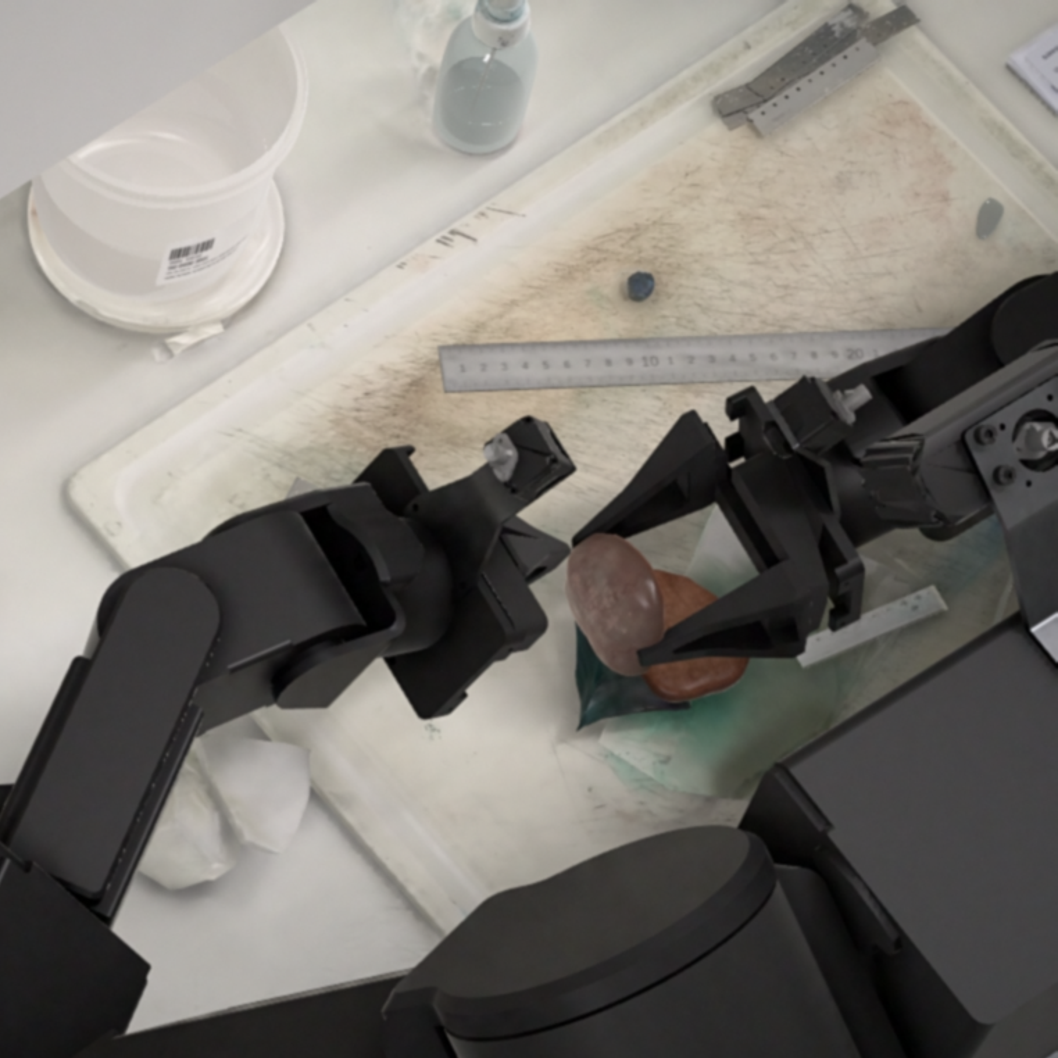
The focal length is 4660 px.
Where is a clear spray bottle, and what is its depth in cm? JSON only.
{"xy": [464, 117], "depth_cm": 221.5}
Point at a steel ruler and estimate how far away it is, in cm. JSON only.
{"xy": [499, 361], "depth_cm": 218.0}
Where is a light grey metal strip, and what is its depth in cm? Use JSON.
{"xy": [850, 637], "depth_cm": 213.0}
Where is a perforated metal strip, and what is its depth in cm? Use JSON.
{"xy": [803, 89], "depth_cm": 227.2}
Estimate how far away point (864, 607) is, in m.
2.143
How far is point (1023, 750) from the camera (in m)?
1.533
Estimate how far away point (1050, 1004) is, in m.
1.523
